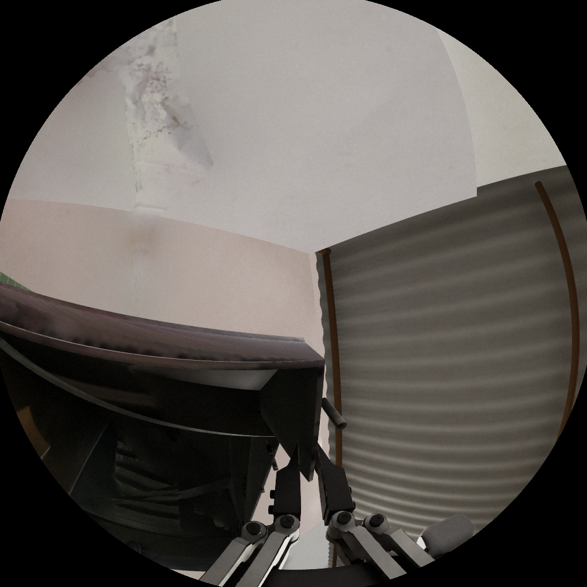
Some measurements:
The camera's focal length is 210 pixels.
less depth (the spot at pixel (345, 257) vs the spot at pixel (89, 410)): the spot at pixel (89, 410)
less depth (the spot at pixel (254, 399) vs the spot at pixel (248, 360)): the spot at pixel (248, 360)
the spot at pixel (417, 429) camera range: 103.8 cm
